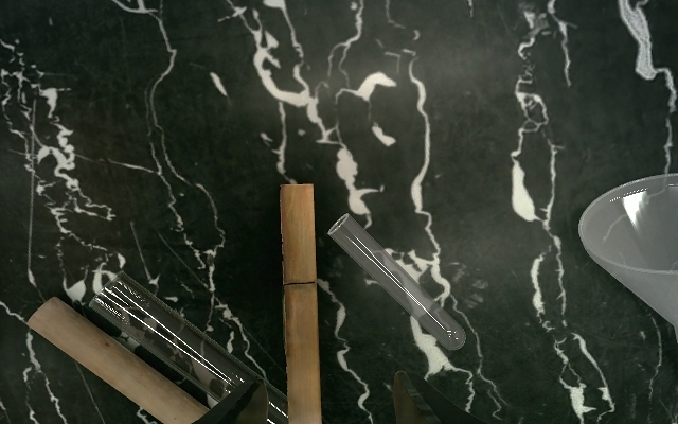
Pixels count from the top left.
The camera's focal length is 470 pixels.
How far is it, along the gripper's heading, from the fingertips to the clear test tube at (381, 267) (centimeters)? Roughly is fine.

6 centimeters

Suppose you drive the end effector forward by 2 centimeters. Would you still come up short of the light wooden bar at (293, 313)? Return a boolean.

true

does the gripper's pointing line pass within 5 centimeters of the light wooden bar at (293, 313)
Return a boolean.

true

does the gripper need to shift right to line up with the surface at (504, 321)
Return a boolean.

true

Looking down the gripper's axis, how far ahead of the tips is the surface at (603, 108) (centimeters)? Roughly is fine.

10 centimeters

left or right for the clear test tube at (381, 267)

right

